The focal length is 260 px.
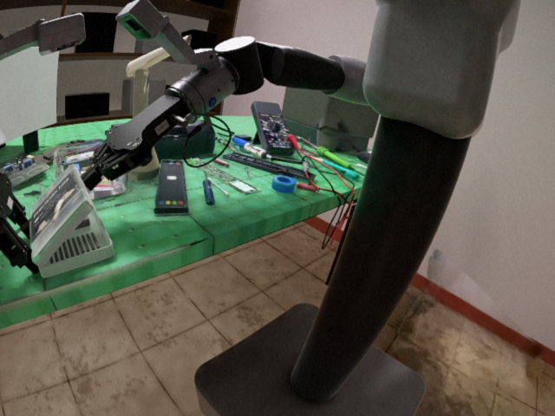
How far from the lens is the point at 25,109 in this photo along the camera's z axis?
35.1cm

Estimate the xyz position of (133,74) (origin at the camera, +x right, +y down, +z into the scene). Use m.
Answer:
(-0.221, -0.205, 0.326)

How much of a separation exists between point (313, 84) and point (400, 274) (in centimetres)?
31.4

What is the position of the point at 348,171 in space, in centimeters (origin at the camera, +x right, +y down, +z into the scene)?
(16.3, -8.5, 59.0)

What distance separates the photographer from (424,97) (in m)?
0.224

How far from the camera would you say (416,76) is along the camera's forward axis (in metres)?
0.223

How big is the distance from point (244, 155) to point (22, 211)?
0.461 m

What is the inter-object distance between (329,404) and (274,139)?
2.225 ft

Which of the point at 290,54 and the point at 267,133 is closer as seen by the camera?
the point at 290,54

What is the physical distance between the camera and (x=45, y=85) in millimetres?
396

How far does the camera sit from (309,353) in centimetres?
47.8

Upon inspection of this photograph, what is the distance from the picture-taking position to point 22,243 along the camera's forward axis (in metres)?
0.153

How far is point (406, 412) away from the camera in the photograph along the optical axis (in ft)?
1.585

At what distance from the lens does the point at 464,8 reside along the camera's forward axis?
160mm

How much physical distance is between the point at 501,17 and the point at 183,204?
0.449 m

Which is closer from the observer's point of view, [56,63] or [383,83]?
[383,83]

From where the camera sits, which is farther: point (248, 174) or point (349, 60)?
point (248, 174)
